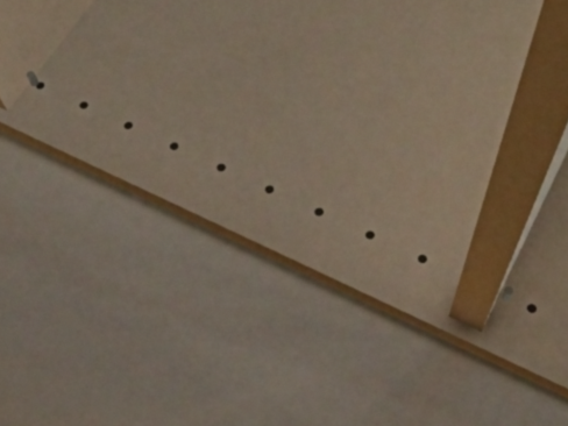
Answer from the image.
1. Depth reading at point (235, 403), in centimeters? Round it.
26 cm
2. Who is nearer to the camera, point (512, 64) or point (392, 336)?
point (392, 336)
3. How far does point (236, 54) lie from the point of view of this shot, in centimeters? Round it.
56 cm
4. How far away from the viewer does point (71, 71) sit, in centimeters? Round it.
57 cm
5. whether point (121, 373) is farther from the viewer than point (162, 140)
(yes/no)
no
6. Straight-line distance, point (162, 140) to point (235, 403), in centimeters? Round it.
30 cm
